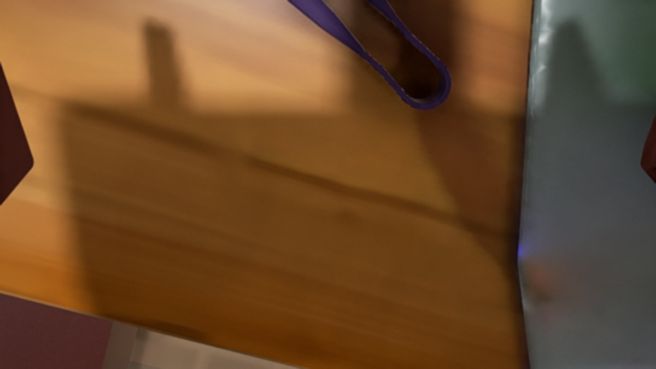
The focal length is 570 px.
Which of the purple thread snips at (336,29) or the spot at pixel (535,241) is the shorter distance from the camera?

Going with the purple thread snips at (336,29).

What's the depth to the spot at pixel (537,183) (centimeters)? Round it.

The camera is 15 centimeters from the spot at pixel (537,183).

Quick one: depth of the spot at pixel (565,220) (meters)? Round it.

Looks like 0.15 meters.

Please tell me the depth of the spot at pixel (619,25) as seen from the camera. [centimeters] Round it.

13 centimeters, roughly.

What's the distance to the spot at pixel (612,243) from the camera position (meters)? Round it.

0.15 meters from the camera.

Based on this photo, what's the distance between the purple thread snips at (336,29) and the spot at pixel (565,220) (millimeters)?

My estimate is 79 millimeters.

